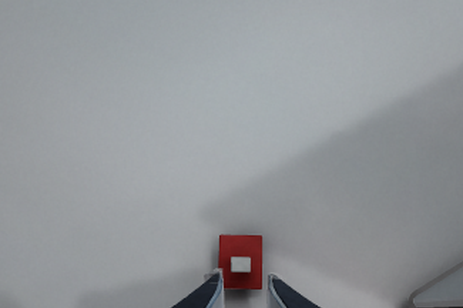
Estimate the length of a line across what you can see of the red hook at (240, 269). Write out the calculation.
Physical size ~ 2.9 cm
Endpoints: (240, 235), (240, 289)
Apparent size = 289 - 235 = 54 px
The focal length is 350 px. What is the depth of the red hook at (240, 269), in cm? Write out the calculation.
Depth = focal length * physical size / apparent size = 350 * 2.9 / 54 = 18.8 cm
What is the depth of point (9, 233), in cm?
20.8
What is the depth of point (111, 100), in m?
0.223
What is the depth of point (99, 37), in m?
0.230
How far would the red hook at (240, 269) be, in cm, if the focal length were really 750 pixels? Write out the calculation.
Depth = focal length * physical size / apparent size = 750 * 2.9 / 54 = 40.3 cm
